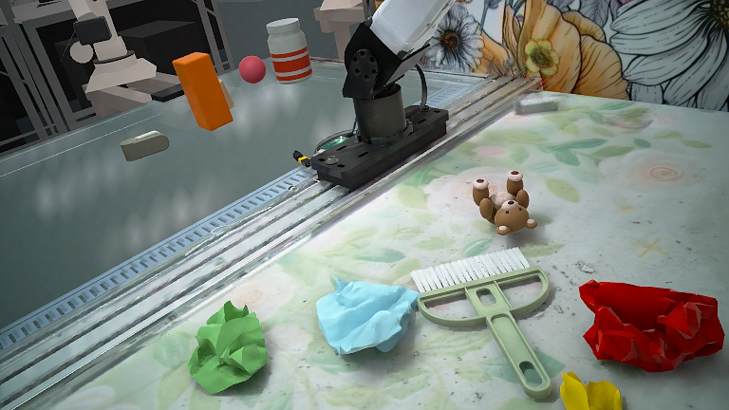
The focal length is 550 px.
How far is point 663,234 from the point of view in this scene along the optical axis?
47.8 cm

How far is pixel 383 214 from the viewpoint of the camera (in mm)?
585

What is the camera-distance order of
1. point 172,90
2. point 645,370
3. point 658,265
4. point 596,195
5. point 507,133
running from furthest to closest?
point 172,90 > point 507,133 > point 596,195 > point 658,265 > point 645,370

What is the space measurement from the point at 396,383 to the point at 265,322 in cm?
13.5

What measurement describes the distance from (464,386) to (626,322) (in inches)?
4.53

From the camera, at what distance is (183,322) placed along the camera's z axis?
481 millimetres

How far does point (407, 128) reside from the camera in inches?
27.19

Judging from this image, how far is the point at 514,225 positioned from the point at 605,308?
0.149 metres

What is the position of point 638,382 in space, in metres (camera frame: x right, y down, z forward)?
(0.174, 0.113, 0.351)

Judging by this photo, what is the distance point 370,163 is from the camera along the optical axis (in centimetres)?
65.6

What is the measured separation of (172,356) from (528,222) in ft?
1.062

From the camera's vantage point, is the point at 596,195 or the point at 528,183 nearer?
the point at 596,195

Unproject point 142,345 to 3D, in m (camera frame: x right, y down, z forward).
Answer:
(-0.186, 0.118, 0.463)

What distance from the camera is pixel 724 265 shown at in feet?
1.417

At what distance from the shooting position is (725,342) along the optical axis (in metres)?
0.367

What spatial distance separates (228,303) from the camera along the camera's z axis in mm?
455

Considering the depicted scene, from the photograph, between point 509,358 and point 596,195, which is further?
point 596,195
